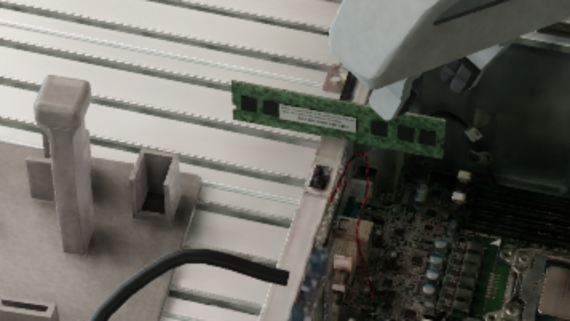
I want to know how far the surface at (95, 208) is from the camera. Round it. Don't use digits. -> one hundred twenty centimetres
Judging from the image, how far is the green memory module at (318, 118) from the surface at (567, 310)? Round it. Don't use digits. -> twenty-three centimetres
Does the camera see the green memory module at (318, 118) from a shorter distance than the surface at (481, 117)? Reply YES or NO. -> YES
